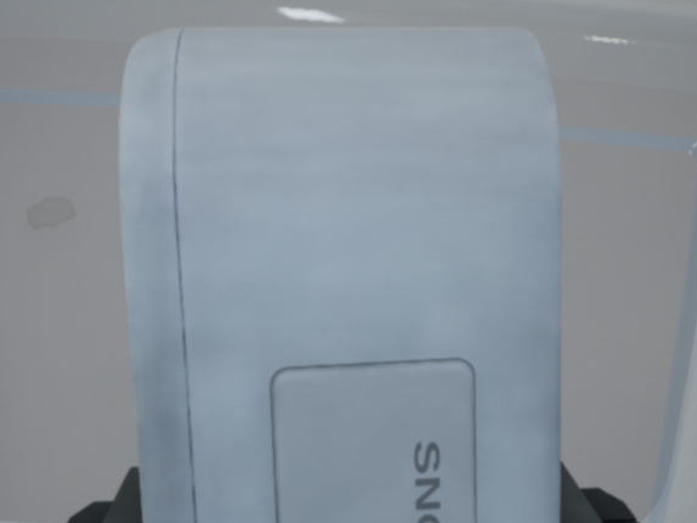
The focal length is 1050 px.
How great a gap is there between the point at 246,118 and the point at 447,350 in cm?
3.2

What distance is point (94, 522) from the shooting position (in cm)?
13.9

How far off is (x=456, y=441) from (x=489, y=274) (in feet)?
0.06

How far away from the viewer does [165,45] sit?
0.12 m

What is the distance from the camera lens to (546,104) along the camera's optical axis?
0.367 ft

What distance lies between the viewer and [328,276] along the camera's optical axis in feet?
0.36

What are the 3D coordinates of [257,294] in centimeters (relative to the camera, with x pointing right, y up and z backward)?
(-0.9, -0.3, -11.0)

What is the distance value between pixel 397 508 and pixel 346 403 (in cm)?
1.3

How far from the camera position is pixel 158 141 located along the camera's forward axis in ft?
0.35

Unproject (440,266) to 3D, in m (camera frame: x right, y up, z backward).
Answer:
(0.010, -0.001, -0.111)

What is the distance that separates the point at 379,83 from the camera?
0.367 feet

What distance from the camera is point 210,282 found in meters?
0.11

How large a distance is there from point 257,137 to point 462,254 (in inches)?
0.97

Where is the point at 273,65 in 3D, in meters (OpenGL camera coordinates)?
(-0.008, 0.021, -0.113)

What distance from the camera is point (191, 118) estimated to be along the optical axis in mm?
109

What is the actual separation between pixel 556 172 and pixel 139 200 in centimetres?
4.3

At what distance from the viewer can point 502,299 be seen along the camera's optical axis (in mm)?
112
